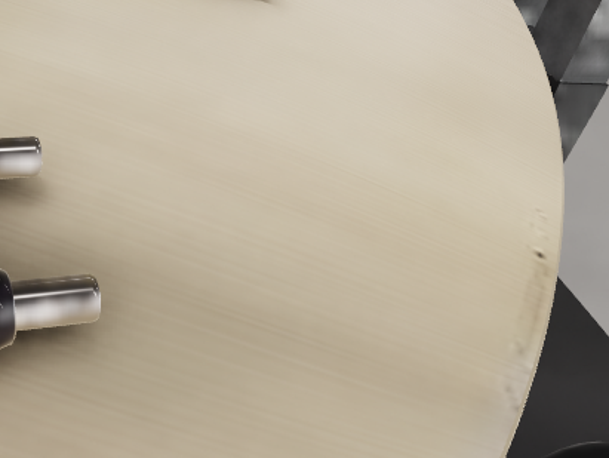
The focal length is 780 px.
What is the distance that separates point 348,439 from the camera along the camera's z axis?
95 millimetres

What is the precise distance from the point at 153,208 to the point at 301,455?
0.151 feet

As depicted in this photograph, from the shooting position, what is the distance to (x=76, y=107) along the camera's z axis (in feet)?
0.43

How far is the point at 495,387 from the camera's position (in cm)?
11.1

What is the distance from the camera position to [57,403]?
0.279 feet

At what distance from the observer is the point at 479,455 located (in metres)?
0.10

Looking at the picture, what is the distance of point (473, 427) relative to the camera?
104mm

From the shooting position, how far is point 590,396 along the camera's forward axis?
0.89 metres

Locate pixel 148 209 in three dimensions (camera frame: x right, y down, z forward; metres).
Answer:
(-0.023, -0.003, 0.116)

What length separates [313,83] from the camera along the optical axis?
0.16m

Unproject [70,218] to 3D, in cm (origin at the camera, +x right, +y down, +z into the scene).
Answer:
(-3.4, -0.2, 10.9)

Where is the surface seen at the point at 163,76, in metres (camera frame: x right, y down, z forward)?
(-0.026, -0.030, 0.148)

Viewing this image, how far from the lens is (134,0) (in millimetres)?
171
